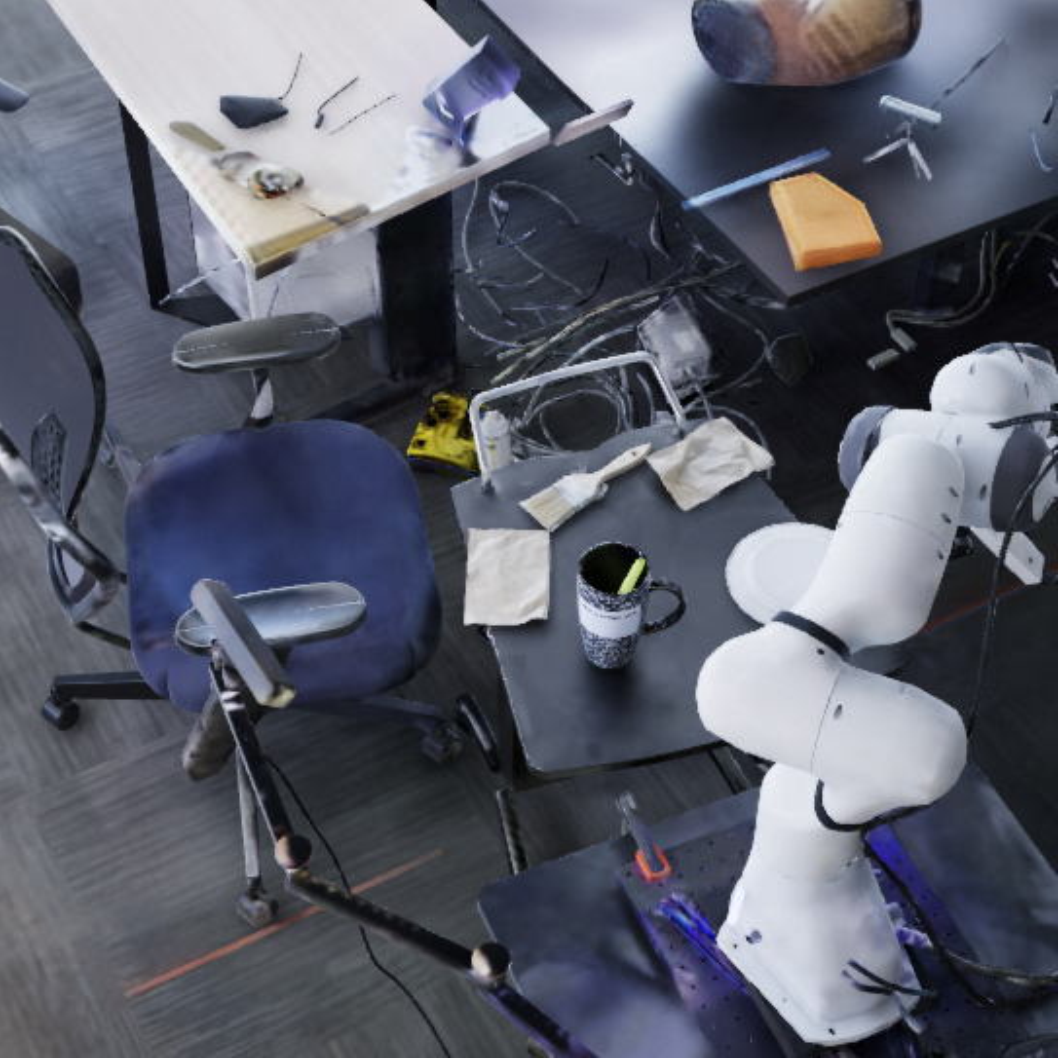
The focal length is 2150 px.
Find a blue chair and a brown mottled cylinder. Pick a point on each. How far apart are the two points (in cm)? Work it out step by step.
Blue chair: pixel (250, 527), depth ≈ 316.9 cm
Brown mottled cylinder: pixel (801, 8), depth ≈ 366.2 cm
Gap across the image ≈ 124.6 cm
Depth gap = 366.2 − 316.9 = 49.3 cm
Total distance = √(gap across the image² + depth gap²) = √(124.6² + 49.3²) = 134.0 cm
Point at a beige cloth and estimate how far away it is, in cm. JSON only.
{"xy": [702, 472], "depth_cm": 289.3}
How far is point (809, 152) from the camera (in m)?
3.65
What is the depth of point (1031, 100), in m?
3.74
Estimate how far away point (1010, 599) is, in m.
3.64
